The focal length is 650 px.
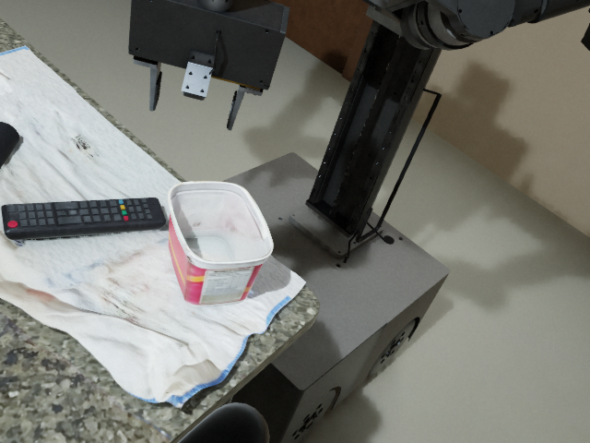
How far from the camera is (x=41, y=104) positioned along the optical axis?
0.877m

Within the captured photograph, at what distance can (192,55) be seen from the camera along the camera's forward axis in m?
0.695

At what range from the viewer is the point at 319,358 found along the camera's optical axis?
127.6 cm

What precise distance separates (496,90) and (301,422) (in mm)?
1679

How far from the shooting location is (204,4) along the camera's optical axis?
64.8 centimetres

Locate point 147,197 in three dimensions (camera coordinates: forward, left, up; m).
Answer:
(0.795, 0.180, 0.030)

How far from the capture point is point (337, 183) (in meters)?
1.528

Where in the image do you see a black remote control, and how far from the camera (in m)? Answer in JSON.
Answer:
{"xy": [78, 212], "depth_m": 0.715}

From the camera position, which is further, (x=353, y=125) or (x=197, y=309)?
(x=353, y=125)

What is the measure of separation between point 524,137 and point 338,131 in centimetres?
136.5

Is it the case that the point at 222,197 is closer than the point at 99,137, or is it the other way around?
the point at 222,197

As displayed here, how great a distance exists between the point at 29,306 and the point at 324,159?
3.102 ft

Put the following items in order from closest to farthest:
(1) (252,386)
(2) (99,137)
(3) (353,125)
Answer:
1. (2) (99,137)
2. (1) (252,386)
3. (3) (353,125)

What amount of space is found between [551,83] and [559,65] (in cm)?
7.1

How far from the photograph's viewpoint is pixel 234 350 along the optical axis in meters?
0.649

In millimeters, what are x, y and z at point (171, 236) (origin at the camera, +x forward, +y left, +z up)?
(707, 134, -16)

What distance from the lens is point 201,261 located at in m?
0.629

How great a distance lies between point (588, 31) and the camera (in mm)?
852
